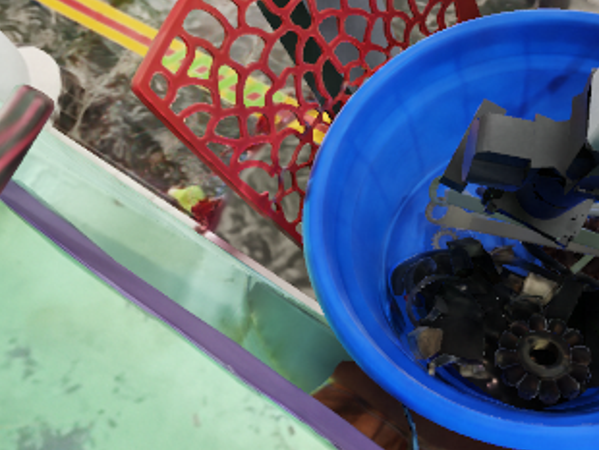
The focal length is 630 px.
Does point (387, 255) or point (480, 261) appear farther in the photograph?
point (387, 255)

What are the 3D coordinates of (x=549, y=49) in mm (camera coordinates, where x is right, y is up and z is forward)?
(302, 212, 731)

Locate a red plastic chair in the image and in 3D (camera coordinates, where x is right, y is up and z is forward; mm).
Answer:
(186,138), at (-123, 97, 716)

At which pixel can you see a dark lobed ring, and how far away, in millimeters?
(518, 340), 676 millimeters

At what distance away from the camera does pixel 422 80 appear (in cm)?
75.2

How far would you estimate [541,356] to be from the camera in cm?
69.9

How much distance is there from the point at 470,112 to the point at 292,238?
0.987ft

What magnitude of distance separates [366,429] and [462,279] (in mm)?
240

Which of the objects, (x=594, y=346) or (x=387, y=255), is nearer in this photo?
(x=594, y=346)

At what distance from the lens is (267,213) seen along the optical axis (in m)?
0.847

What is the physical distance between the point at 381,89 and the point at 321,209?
0.165 meters

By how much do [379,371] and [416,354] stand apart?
0.346 feet

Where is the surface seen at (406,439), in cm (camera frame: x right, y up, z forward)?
(11.3, -22.3, 65.9)

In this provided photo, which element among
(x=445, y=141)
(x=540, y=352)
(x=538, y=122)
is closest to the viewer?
(x=538, y=122)

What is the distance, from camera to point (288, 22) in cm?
78.2

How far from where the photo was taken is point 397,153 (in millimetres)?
797

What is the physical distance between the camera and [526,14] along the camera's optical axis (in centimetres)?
69.9

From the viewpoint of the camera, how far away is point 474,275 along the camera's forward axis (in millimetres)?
805

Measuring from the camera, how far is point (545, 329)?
681mm
